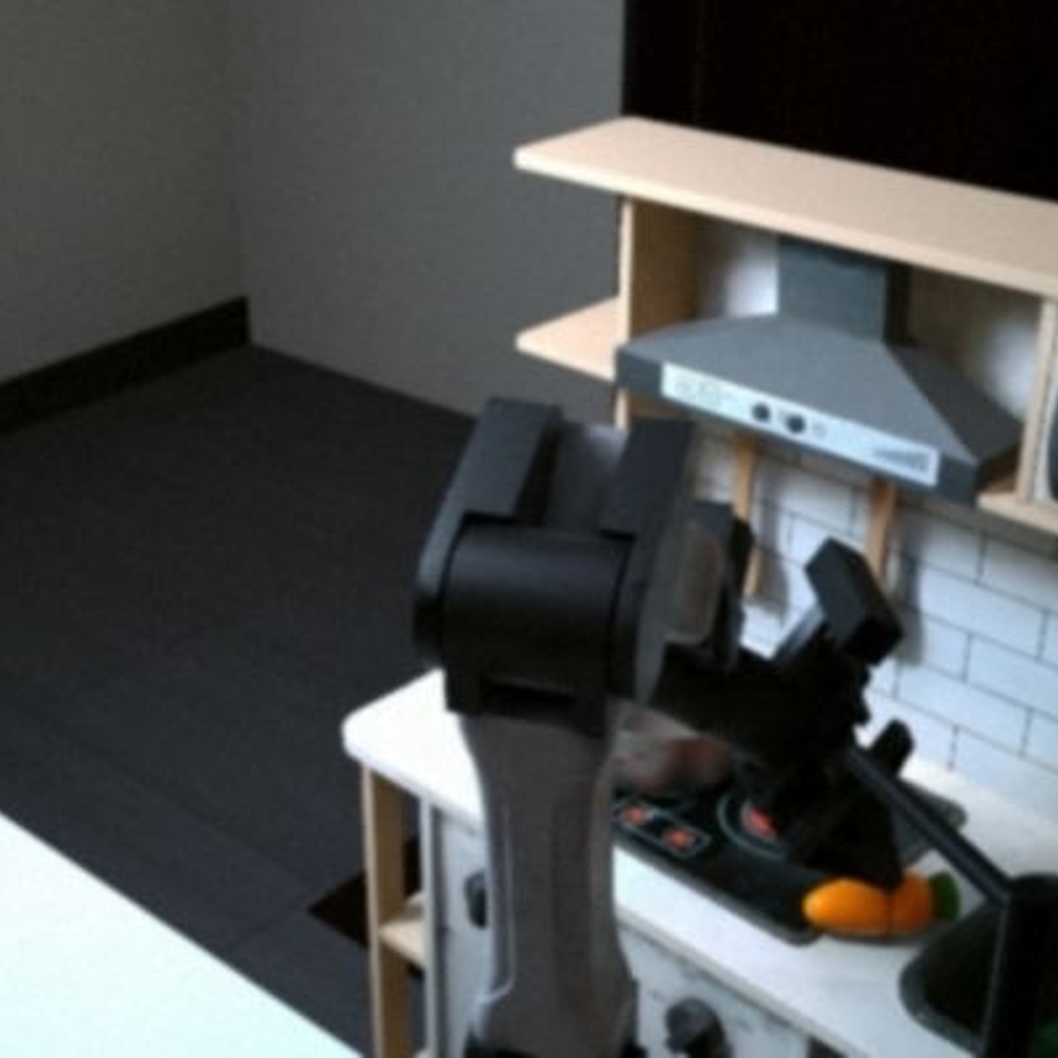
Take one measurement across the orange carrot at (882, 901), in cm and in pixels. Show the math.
Real size ≈ 9.2 cm
Edge pixels: (804, 901), (959, 901)
Size in the image = 959 − 804 = 155 px
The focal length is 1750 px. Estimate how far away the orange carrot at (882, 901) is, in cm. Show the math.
Depth = focal length × real size ÷ size in the image = 1750 × 9.2 ÷ 155 = 103.9 cm
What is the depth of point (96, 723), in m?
2.35
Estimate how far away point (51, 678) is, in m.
2.45
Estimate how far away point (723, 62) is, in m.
1.95
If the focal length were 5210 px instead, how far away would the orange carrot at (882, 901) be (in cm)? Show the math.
Depth = focal length × real size ÷ size in the image = 5210 × 9.2 ÷ 155 = 309.2 cm
